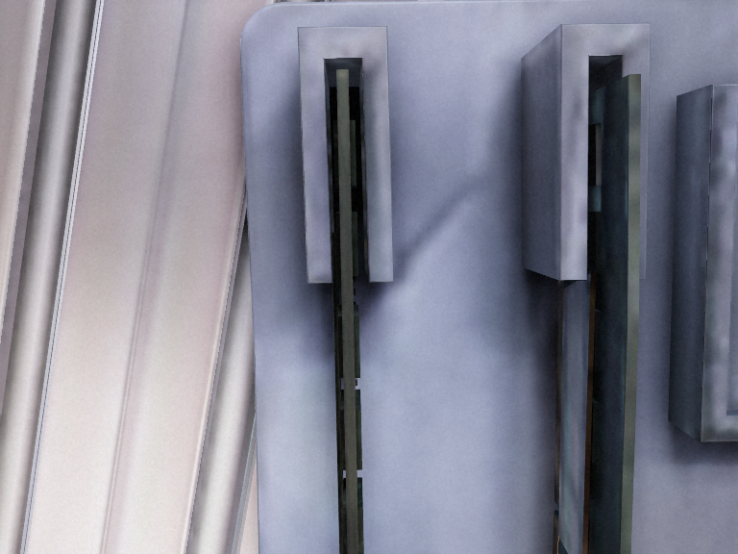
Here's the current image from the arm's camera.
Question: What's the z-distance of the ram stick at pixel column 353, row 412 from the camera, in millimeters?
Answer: ~92 mm

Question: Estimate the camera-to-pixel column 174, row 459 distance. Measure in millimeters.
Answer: ~130 mm

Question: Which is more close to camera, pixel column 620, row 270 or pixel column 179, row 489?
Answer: Pixel column 620, row 270

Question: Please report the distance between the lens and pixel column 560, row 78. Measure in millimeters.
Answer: ~95 mm

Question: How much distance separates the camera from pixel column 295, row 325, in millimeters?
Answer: ~121 mm

